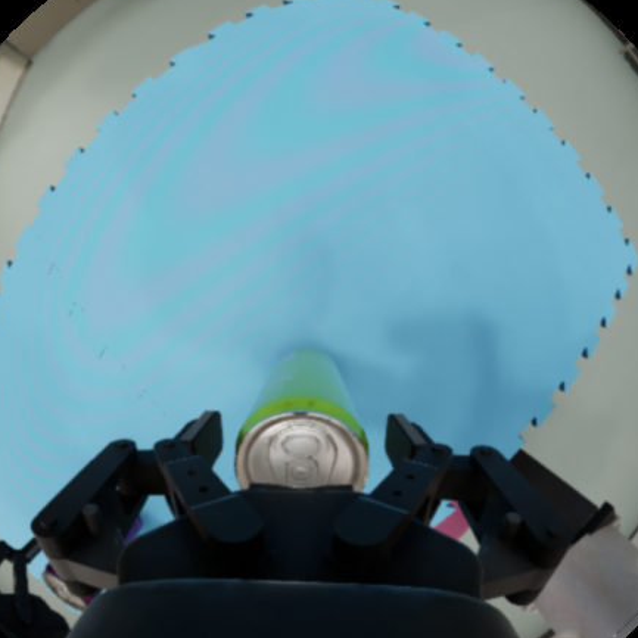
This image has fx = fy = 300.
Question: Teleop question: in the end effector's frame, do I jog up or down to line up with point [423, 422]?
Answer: Down

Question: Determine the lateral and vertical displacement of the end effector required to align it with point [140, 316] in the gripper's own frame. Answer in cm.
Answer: 15.4 centimetres to the left, 5.4 centimetres up

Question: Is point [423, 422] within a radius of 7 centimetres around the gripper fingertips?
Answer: No

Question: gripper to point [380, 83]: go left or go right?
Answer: Right

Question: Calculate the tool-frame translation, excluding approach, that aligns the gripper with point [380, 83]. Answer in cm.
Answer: 7.4 centimetres to the right, 29.4 centimetres up

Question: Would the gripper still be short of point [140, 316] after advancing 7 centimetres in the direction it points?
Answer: Yes

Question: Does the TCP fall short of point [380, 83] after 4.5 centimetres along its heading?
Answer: Yes

